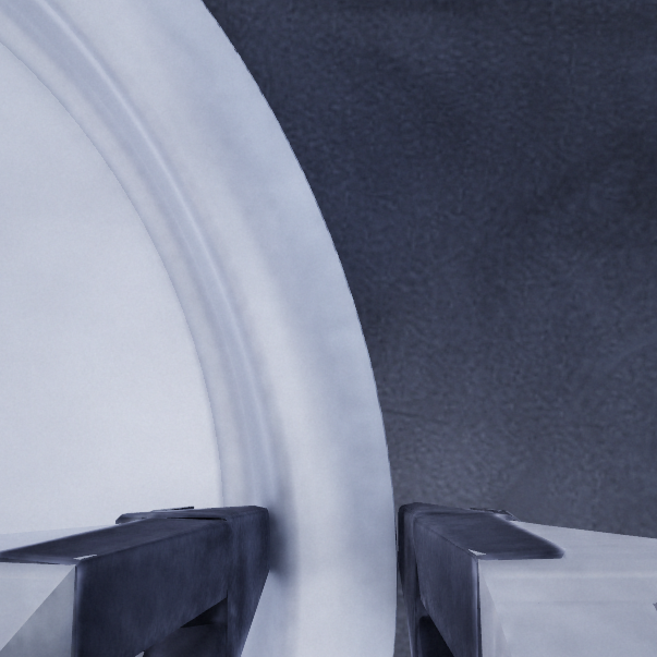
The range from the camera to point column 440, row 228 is twenty centimetres.
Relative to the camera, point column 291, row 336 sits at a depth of fourteen centimetres.
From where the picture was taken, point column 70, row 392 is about seventeen centimetres away.
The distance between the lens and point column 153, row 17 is thirteen centimetres.
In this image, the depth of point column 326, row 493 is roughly fourteen centimetres.
